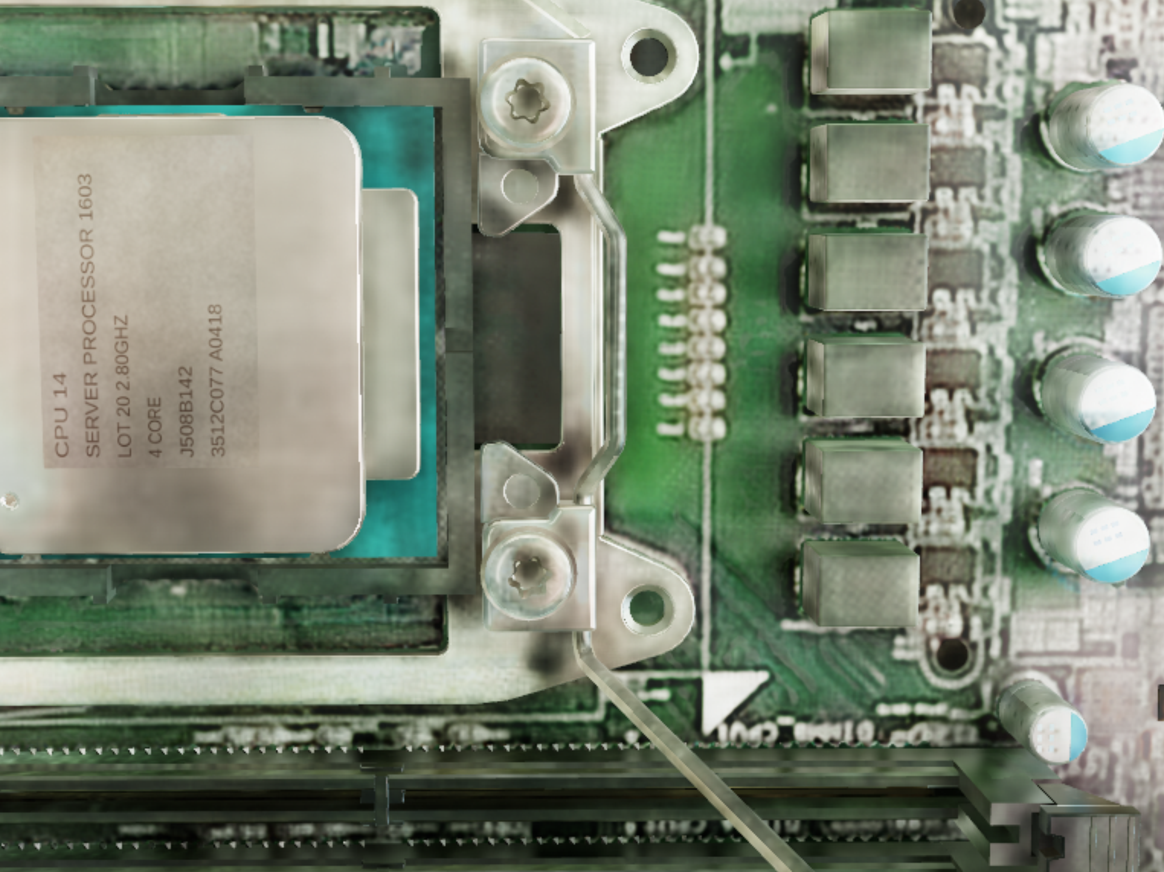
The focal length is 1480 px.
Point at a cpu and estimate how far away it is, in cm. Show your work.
Position in the image: (287, 294)
Edge pixels: (166, 105), (169, 557)
Size in pixels = √((169 - 166)² + (557 - 105)²) = 452 px
True size ≈ 4.4 cm
Distance from the camera = focal length × true size / size in pixels = 1480 × 4.4 / 452 = 14.4 cm
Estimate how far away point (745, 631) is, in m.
0.155
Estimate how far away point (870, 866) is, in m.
0.152
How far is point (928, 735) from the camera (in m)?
0.156
